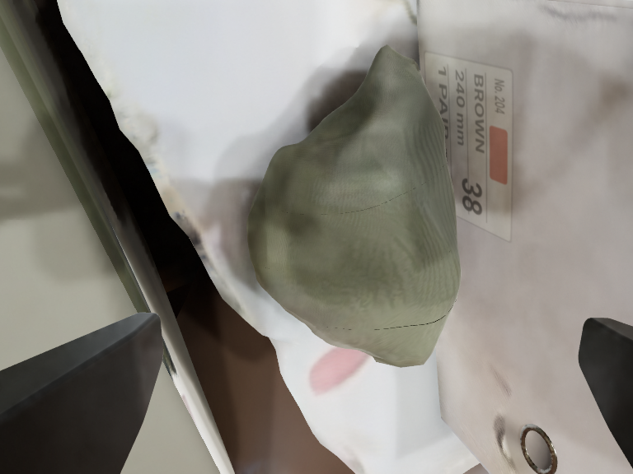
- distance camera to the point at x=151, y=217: 69.9 cm
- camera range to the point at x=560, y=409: 20.6 cm
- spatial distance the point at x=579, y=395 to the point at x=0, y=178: 22.7 cm
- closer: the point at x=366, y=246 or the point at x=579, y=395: the point at x=366, y=246
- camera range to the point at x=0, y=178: 19.8 cm
